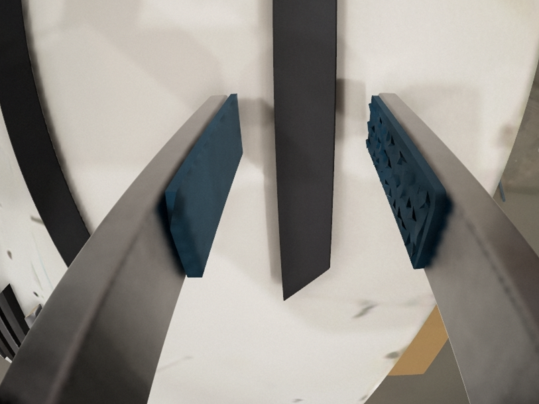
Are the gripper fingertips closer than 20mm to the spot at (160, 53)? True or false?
False.

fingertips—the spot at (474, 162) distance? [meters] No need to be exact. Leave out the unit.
0.07

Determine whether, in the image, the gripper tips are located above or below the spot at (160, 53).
Below.

